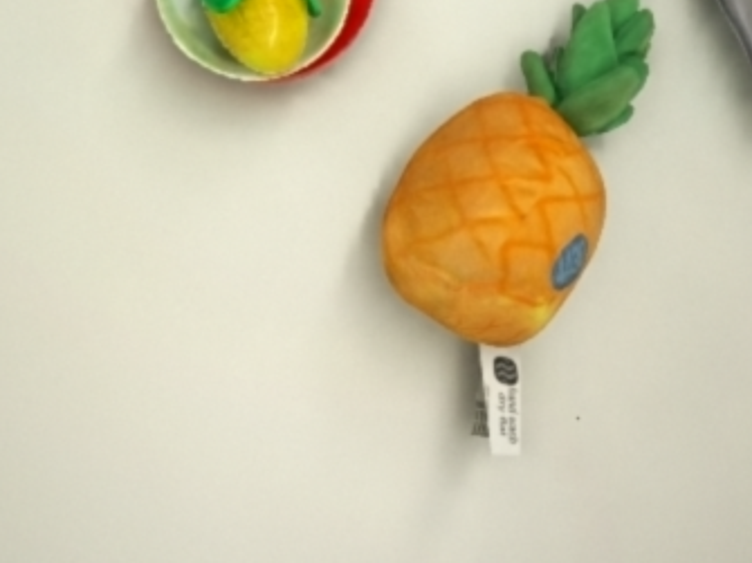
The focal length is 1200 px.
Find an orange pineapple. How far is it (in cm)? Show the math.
Pixel: (468, 200)
Opposite edges: (408, 161), (601, 232)
Size in pixels = √((601 - 408)² + (232 - 161)²) = 206 px
Actual size ≈ 8.1 cm
Depth = focal length · actual size / size in pixels = 1200 · 8.1 / 206 = 47.2 cm
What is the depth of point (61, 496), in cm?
50.2
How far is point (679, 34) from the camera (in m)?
0.56
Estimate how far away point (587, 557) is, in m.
0.51
